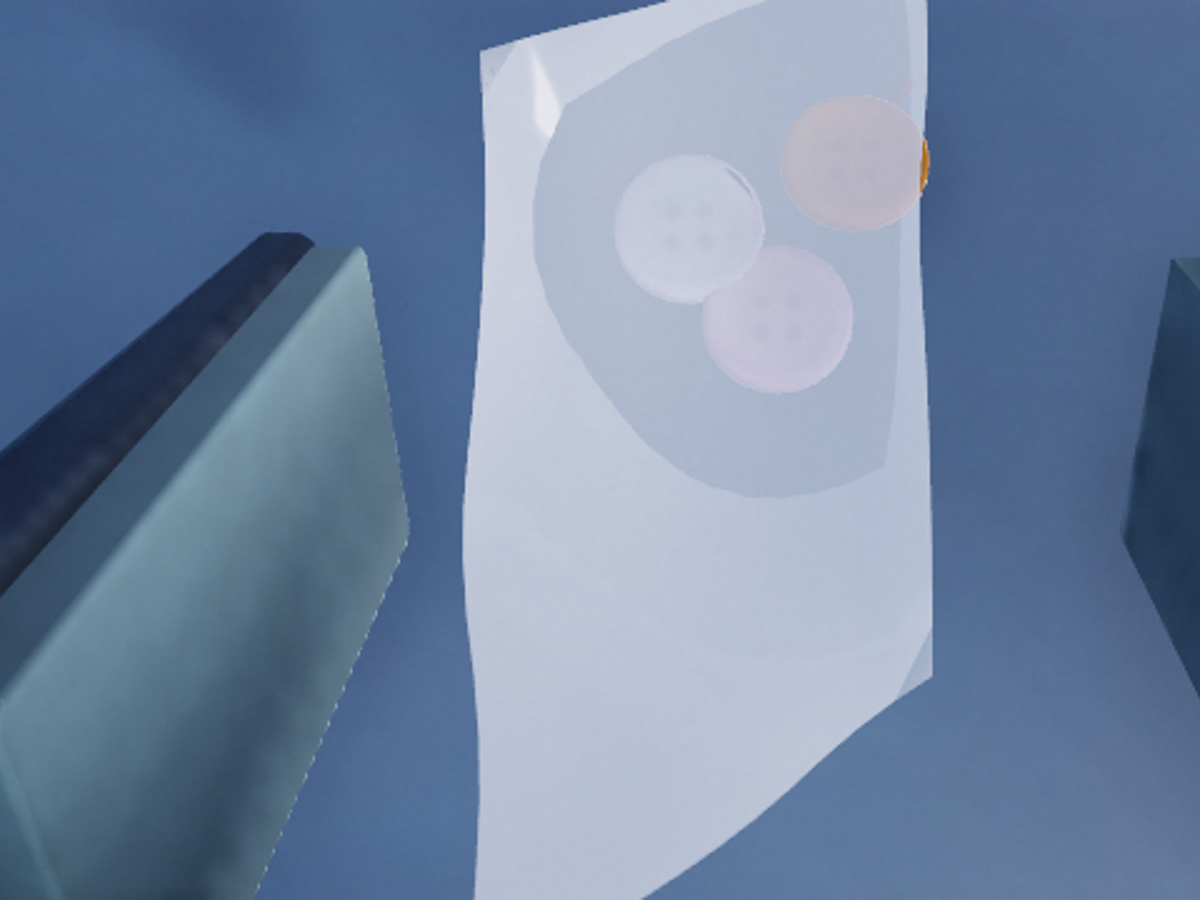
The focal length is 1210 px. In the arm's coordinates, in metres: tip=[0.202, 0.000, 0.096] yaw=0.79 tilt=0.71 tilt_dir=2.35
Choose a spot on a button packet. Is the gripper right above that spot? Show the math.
Button packet: at (708, 548)
Where the gripper would land: (752, 481)
Error right in the image ≈ -0.004 m
Error up in the image ≈ -0.007 m
Image right, in the arm's axes = (cos(yaw), sin(yaw)) = (cos(0.79), sin(0.79)) = (0.704, 0.710)
Image up, in the arm's axes = (-sin(yaw), cos(yaw)) = (-0.710, 0.704)
Move = error right × image right + error up × image up = -0.004 × (0.704, 0.710) + (-0.007) × (-0.710, 0.704) = (0.002, -0.008) m
Goal = tip + move = (0.202, 0.000) + (0.002, -0.008) = (0.204, -0.008) m
Distance to move = √(0.002² + (-0.008)²) = 0.008 m
Lined up (within 0.02 m)? 0.008 < 0.02, so yes
